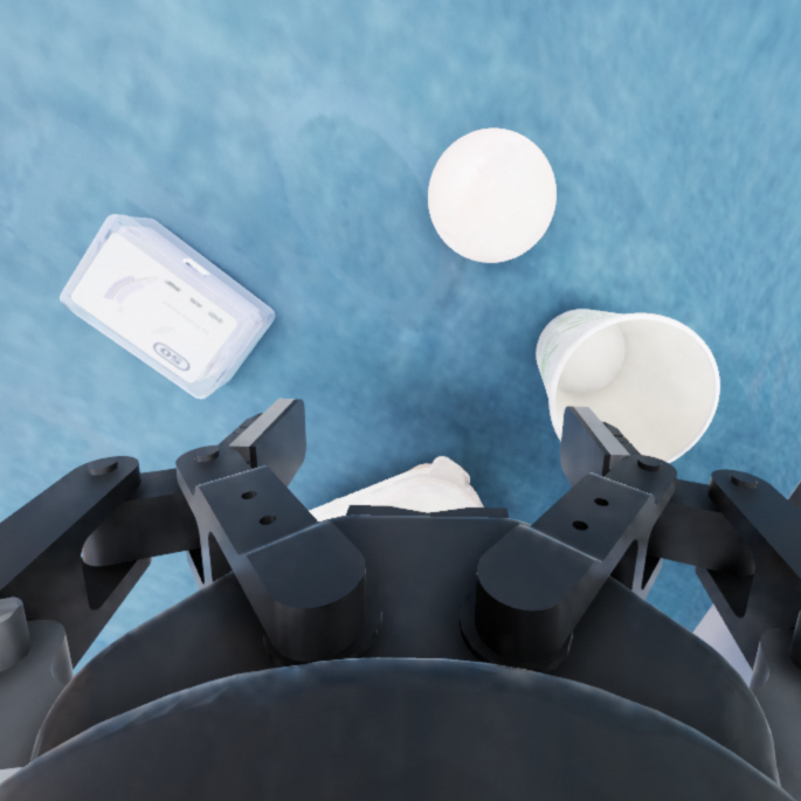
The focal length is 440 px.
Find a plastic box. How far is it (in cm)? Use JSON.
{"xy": [143, 268], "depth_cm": 22.4}
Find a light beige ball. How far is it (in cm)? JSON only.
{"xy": [509, 200], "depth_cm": 19.2}
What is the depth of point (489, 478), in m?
0.289
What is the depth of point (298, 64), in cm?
23.2
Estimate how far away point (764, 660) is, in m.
0.064
